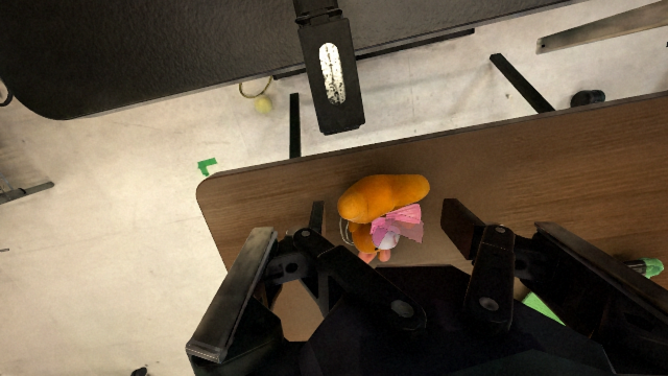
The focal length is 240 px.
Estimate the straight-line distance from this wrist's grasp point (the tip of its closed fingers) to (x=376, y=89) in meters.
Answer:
0.742

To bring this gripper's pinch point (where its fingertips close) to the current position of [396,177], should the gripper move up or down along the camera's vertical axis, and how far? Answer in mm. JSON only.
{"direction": "up", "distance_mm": 19}

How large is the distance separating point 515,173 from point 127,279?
4.897 ft

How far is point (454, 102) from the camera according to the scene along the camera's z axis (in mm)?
830

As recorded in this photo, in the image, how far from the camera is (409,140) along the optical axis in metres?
0.170

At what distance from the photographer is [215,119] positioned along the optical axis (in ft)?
2.795

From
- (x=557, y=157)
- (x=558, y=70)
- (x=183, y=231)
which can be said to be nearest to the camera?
(x=557, y=157)

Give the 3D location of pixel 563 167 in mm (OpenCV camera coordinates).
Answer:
(166, -15, 174)

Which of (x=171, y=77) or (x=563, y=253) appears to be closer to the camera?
(x=563, y=253)

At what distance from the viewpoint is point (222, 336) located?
0.063 meters

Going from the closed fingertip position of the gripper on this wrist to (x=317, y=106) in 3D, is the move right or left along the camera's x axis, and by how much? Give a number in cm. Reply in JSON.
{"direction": "left", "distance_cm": 3.8}

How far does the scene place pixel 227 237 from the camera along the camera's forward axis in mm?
194

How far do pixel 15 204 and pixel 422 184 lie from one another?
1.580 m

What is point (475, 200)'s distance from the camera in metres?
0.183

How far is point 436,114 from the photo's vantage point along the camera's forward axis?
0.844 meters

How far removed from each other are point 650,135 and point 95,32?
13.25 inches

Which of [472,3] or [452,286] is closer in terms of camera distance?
[452,286]

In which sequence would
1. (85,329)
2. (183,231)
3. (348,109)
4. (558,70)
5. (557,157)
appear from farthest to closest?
(85,329), (183,231), (558,70), (557,157), (348,109)

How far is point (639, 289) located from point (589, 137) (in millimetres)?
141

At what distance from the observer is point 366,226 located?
0.163 meters

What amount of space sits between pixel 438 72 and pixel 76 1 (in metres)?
0.883

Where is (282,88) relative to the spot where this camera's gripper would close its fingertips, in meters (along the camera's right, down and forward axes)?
(-0.208, -0.351, 0.646)

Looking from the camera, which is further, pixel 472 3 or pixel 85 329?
pixel 85 329

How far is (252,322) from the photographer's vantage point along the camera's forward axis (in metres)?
0.070

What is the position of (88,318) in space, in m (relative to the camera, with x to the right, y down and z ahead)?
(-1.223, 0.647, 1.193)

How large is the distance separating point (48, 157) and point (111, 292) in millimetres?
656

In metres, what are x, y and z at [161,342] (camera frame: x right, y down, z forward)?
(-0.902, 0.804, 1.252)
